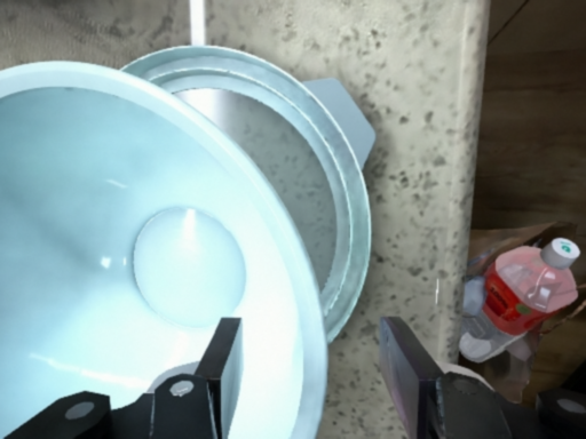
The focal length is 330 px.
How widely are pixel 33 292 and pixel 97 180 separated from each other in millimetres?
72

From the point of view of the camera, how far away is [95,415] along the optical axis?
64mm

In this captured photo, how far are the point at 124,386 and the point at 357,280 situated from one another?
143 mm

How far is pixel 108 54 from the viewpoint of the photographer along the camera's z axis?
0.624 feet

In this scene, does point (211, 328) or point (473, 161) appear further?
point (211, 328)

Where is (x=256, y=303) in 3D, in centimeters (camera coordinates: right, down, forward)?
(-1.9, 4.5, 17.6)

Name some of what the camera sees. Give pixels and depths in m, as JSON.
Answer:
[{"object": "bottle", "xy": [513, 280], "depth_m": 0.430}]

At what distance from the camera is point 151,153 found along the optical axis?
0.158 metres

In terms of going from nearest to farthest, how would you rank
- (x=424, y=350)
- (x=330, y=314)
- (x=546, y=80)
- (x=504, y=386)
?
(x=424, y=350), (x=330, y=314), (x=504, y=386), (x=546, y=80)

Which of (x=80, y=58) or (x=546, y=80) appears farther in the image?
(x=546, y=80)

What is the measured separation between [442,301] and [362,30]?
5.51 inches

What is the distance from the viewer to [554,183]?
872 millimetres

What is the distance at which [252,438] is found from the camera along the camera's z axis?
0.458 feet

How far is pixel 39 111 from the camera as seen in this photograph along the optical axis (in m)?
0.126

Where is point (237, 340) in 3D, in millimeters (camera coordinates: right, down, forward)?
(-18, 38, 104)

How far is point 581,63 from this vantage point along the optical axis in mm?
820

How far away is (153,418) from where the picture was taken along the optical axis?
0.208 feet

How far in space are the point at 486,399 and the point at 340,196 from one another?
11.2 cm
